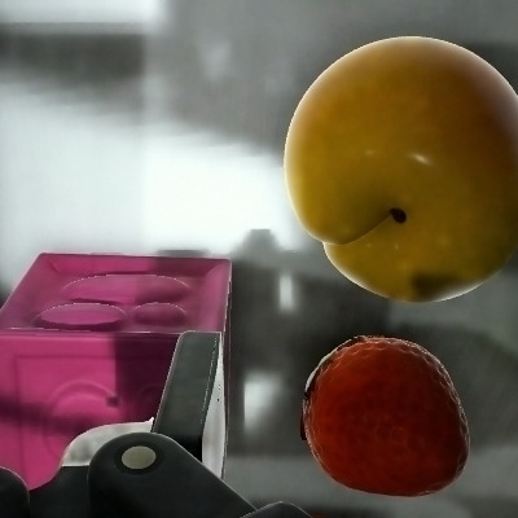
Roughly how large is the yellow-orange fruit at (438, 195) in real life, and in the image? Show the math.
Real size: about 5.9 cm
Endpoints: (332, 63), (498, 270)
Apparent size = sqrt((498 - 332)^2 + (270 - 63)^2) = 265 px
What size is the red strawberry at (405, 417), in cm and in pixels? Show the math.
Real size: about 4.4 cm
Endpoints: (303, 404), (467, 426)
Apparent size = sqrt((467 - 303)^2 + (426 - 404)^2) = 165 px
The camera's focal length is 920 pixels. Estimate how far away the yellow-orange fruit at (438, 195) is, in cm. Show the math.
Distance = focal length * real size / apparent size = 920 * 5.9 / 265 = 20.5 cm
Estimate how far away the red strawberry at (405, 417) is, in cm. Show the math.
Distance = focal length * real size / apparent size = 920 * 4.4 / 165 = 24.5 cm
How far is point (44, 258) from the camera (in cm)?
25.2
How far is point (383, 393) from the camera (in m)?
0.232
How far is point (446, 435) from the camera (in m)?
0.232
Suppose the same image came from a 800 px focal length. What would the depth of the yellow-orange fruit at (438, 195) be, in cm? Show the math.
Distance = focal length * real size / apparent size = 800 * 5.9 / 265 = 17.8 cm
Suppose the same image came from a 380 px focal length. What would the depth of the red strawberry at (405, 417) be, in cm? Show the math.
Distance = focal length * real size / apparent size = 380 * 4.4 / 165 = 10.1 cm
